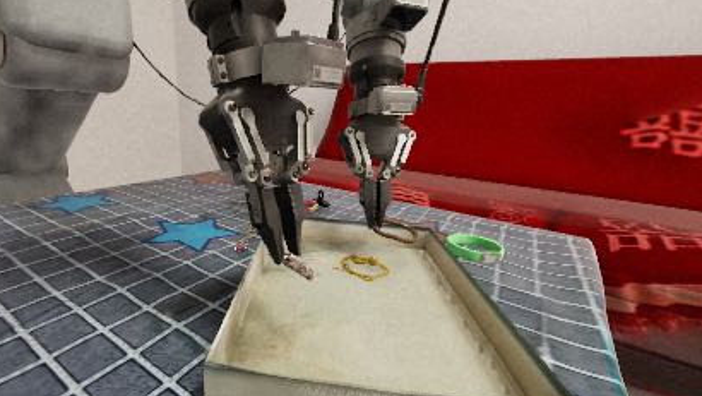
Going straight from the rectangular tray at (x=418, y=319) to the green bangle at (x=492, y=246) covers 24.3 cm.
Along the camera's viewing axis, the green bangle at (x=492, y=246) is 50.2 cm out.
The camera is separated from the spot at (x=86, y=83) by 55.1 cm.
The distance of the spot at (x=516, y=360) from the spot at (x=271, y=127) is about 24.1 cm.
Along the camera's viewing axis, the rectangular tray at (x=418, y=319) is 30.4 cm out.
The spot at (x=380, y=9) appears at a camera distance of 37.7 cm.
